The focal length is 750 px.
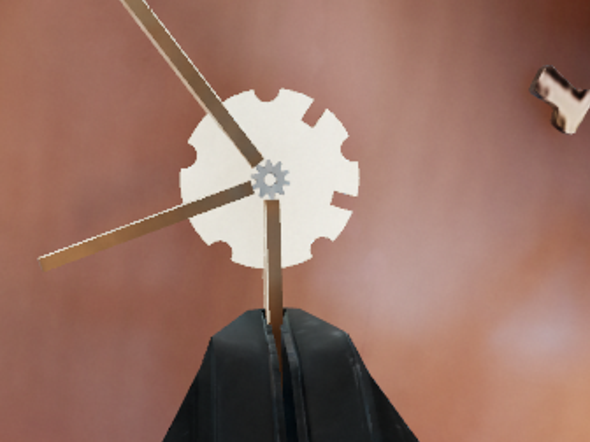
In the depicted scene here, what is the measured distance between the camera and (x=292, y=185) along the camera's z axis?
0.121 metres

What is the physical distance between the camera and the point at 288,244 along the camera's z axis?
0.122 meters

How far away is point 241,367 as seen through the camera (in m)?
0.090

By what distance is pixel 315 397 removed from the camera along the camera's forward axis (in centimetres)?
8.6

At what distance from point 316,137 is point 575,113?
0.178 feet

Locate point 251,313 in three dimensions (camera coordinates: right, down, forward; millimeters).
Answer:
(-7, 15, 119)

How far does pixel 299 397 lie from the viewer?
88 millimetres

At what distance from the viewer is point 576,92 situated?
14.6 cm

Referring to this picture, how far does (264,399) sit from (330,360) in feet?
0.037

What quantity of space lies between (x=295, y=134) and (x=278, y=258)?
0.021 meters

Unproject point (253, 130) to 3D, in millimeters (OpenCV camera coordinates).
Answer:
(-7, -14, 120)

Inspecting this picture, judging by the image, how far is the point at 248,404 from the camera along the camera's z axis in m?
0.084

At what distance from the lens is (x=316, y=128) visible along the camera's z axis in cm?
12.1
